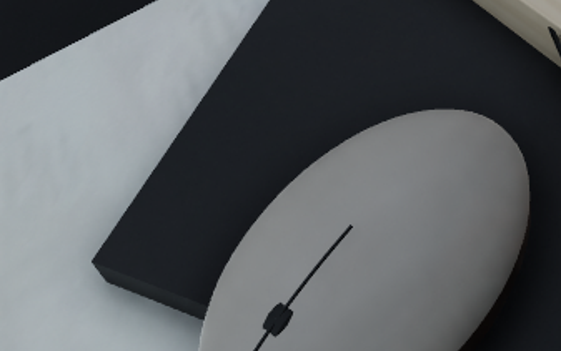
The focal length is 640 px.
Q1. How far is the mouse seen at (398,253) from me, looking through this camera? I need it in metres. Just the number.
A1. 0.152

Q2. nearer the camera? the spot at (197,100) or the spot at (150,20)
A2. spot at (197,100)

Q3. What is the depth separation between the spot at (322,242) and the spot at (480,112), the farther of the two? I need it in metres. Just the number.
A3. 0.059

